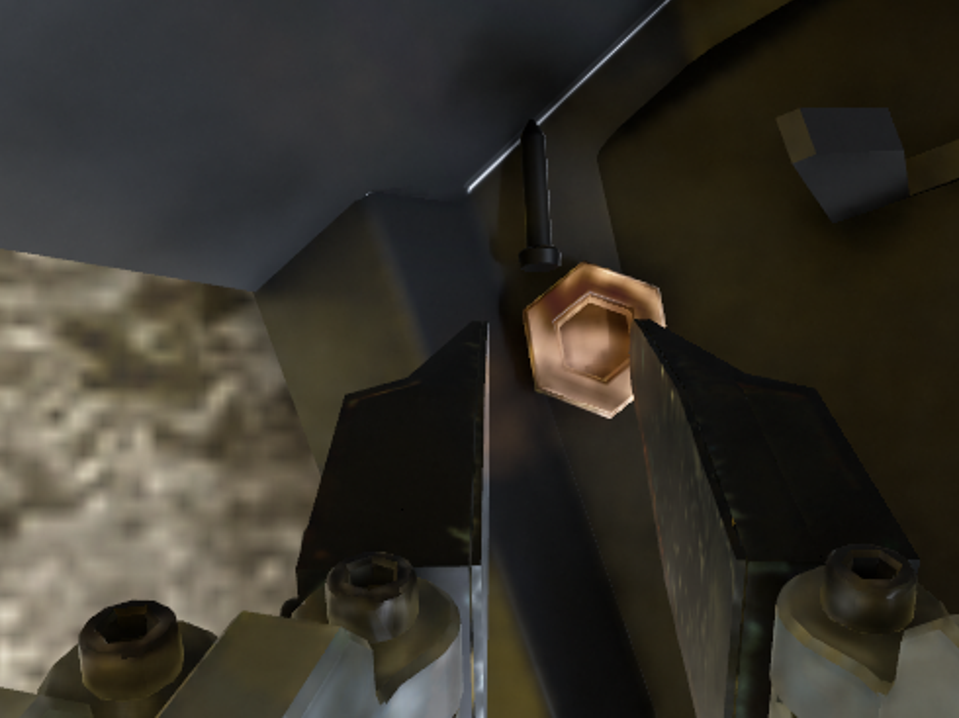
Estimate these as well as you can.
Up or down in image to aim the jaws at point <171, 22>	up
the long black screw forward distance from tips along the gripper's axis	69 mm
hand lateral shift for point <171, 22>	45 mm left
fingertip centering move for the long black screw	1 mm left, 1 mm up
